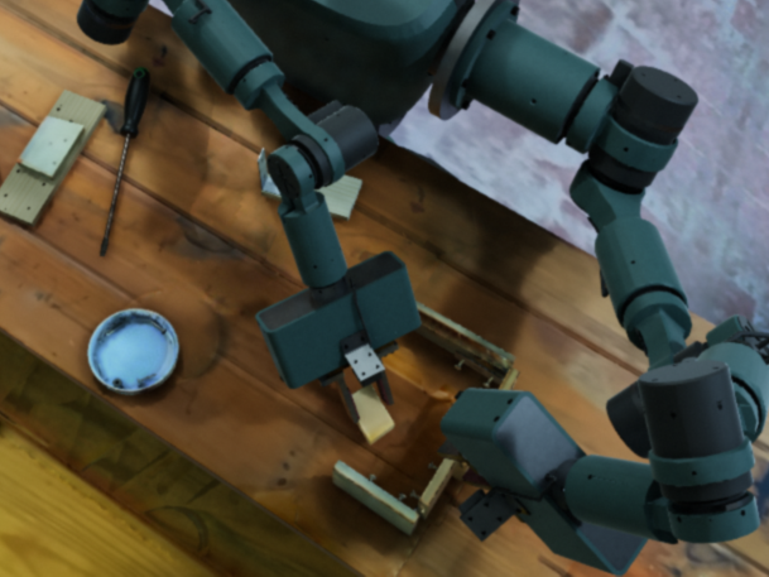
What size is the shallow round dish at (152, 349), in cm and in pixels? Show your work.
Physical span ≈ 9.7 cm
Edge pixels: (88, 350), (177, 350)
Span in pixels = 177 - 88 = 89 px
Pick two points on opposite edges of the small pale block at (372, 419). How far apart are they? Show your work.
Physical span ≈ 5.4 cm
Edge pixels: (356, 391), (382, 435)
Span in pixels = sqrt((382 - 356)^2 + (435 - 391)^2) = 51 px
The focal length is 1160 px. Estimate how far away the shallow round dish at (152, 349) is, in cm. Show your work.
Depth = focal length * physical span / span in pixels = 1160 * 9.7 / 89 = 126.4 cm
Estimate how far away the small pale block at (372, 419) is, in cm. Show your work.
Depth = focal length * physical span / span in pixels = 1160 * 5.4 / 51 = 122.8 cm
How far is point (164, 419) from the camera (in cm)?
125.3
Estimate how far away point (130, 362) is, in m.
1.280
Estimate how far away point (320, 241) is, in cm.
109.8
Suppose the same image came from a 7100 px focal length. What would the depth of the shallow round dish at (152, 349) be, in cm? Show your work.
Depth = focal length * physical span / span in pixels = 7100 * 9.7 / 89 = 773.8 cm
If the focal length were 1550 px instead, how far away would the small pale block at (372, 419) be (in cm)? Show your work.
Depth = focal length * physical span / span in pixels = 1550 * 5.4 / 51 = 164.1 cm
